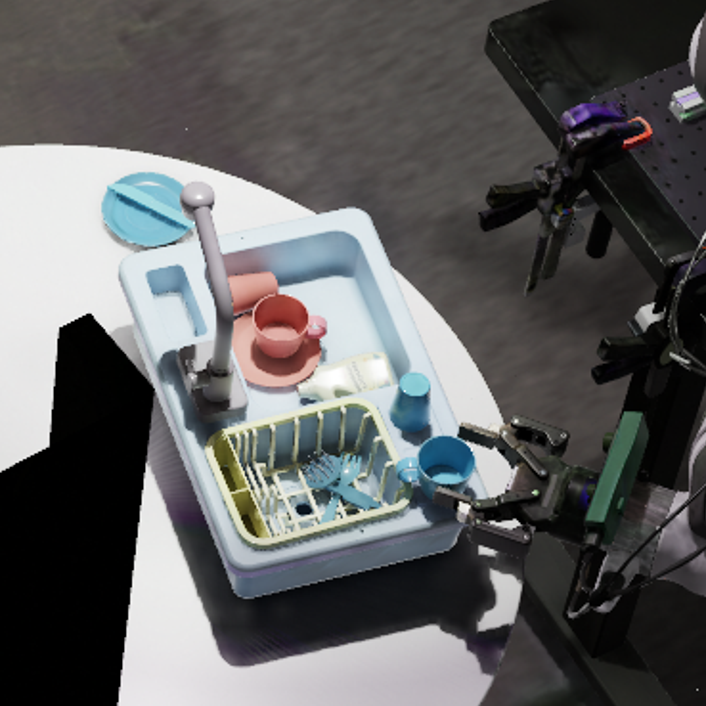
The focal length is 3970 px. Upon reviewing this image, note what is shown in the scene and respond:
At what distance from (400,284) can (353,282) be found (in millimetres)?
81

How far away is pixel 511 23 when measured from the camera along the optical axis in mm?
4419

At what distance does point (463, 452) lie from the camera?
385.7 cm

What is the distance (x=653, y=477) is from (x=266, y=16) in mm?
1306

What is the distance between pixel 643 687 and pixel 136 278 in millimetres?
1272

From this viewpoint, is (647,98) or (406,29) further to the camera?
(406,29)

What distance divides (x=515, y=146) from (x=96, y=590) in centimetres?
352.9

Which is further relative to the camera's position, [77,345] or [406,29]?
[406,29]

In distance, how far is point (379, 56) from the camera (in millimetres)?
5714

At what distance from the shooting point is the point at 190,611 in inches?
152.50

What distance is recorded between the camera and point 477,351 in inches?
213.19

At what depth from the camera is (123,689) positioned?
3.81 meters

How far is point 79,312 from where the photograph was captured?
407.4 cm

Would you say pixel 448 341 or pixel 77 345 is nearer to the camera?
pixel 77 345

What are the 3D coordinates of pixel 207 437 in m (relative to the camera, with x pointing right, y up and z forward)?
(-0.142, -0.082, 3.878)

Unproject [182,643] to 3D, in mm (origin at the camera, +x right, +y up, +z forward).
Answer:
(-165, -281, 3850)

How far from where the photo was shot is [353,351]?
13.226 ft
